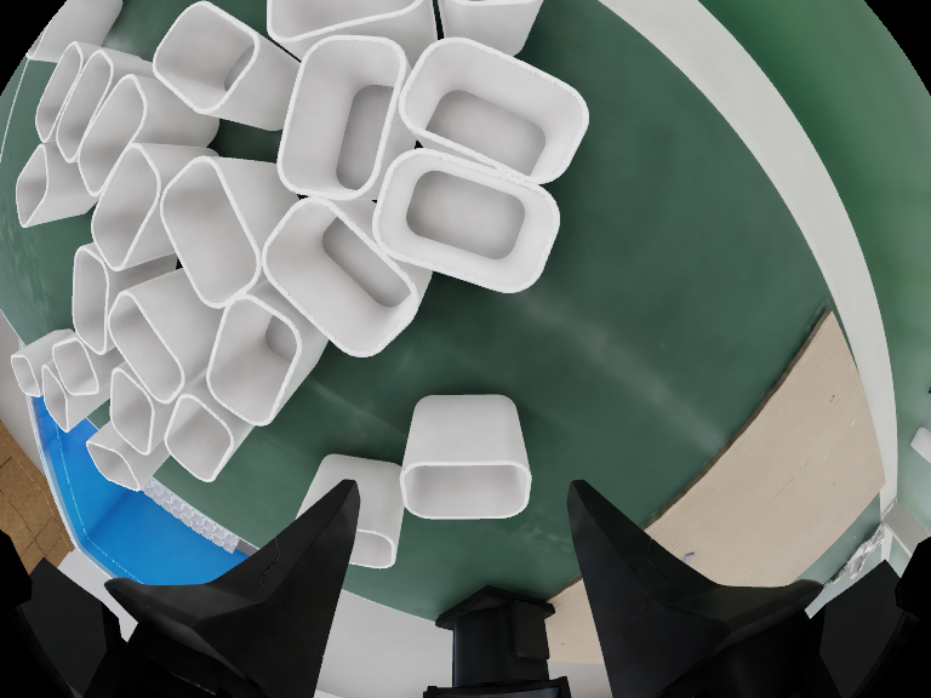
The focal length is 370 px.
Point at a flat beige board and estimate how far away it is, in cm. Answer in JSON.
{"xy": [801, 463], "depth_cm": 16.7}
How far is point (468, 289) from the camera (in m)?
0.129
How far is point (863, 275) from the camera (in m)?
0.120
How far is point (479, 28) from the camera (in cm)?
7.1
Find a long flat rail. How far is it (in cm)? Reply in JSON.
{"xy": [758, 116], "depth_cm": 9.6}
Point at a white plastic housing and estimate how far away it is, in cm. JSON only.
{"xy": [453, 448], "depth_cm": 11.4}
